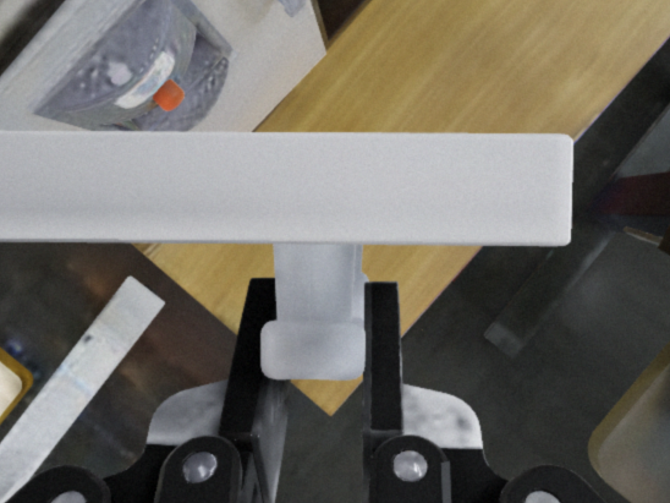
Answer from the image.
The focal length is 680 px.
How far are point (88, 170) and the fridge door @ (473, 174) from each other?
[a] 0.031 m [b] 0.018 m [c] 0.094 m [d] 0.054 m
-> a
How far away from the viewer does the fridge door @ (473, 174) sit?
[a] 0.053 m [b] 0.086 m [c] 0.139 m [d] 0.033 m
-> a
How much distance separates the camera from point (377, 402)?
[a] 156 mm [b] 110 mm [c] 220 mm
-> b
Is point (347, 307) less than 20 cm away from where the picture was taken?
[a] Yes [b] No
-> a
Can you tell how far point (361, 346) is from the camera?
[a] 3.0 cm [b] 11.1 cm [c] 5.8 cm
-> b
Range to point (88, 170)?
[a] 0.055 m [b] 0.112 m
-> a
